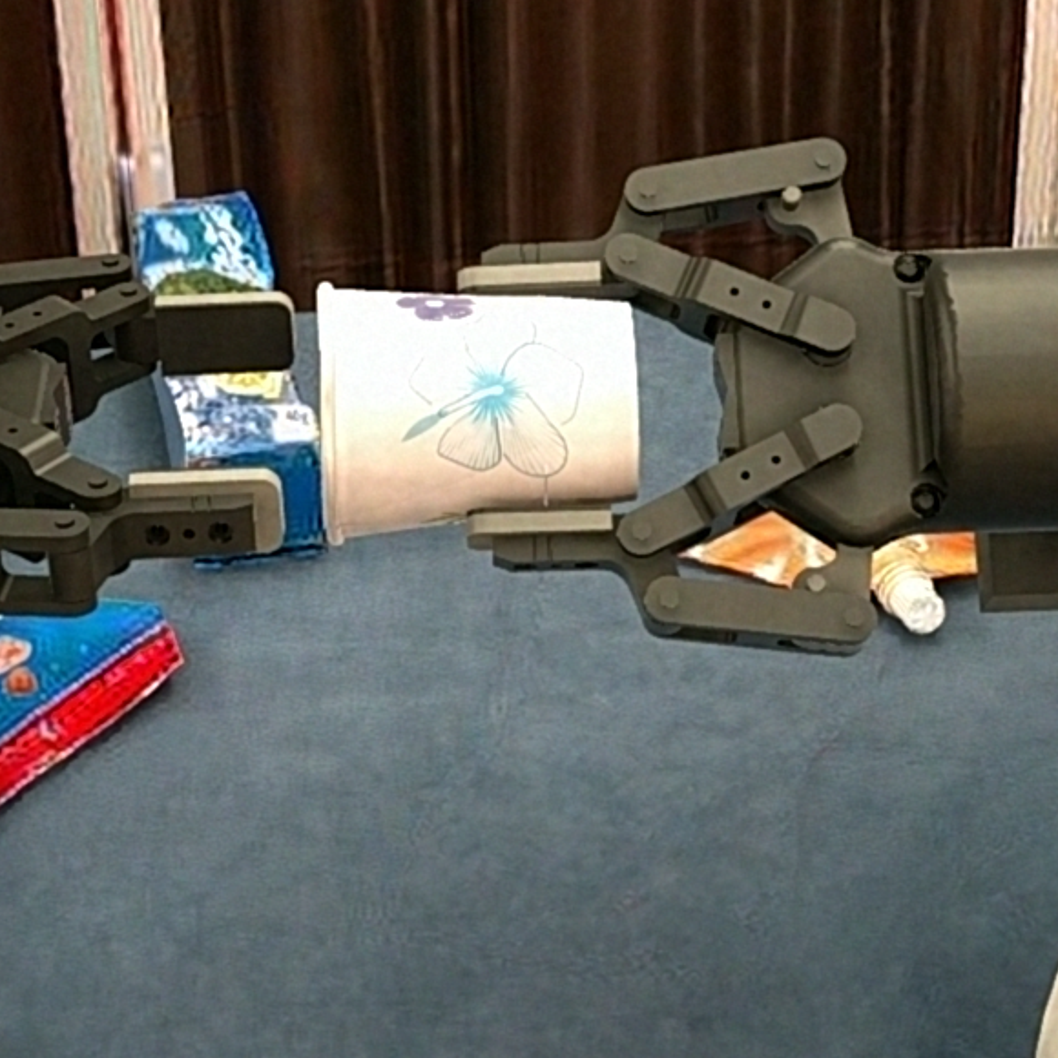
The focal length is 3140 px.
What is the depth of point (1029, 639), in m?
1.107
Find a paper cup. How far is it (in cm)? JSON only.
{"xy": [398, 394], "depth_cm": 79.7}
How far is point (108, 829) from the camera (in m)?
1.030
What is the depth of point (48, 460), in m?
0.792
